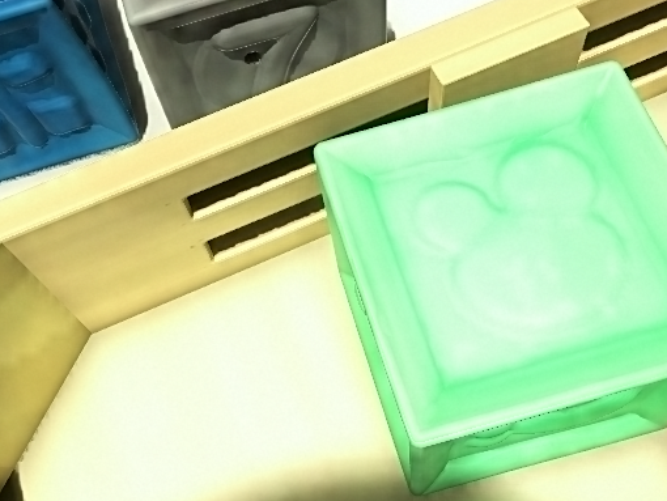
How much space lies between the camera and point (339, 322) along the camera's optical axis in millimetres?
176

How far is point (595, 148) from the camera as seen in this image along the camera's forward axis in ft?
0.441

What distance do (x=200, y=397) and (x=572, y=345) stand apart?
84 millimetres

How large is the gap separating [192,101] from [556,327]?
102 millimetres

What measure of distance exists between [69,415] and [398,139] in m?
0.095

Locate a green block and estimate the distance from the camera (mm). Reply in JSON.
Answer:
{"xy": [487, 322], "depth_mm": 122}

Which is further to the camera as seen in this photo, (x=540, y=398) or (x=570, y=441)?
(x=570, y=441)

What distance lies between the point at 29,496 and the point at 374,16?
12.6 cm

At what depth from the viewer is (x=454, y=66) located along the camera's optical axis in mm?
144

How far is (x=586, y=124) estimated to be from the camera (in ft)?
0.446

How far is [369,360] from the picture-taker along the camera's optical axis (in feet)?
0.552

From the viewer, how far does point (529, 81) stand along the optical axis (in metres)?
0.154

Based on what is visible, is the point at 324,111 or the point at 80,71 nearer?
the point at 324,111

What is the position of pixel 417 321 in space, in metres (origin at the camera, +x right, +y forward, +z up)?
(0.013, 0.123, -0.011)

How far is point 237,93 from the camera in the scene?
186 millimetres

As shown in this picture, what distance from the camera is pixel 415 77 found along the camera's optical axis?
14.6cm

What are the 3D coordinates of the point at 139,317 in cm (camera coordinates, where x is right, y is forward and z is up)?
(-4.4, 18.0, -1.5)
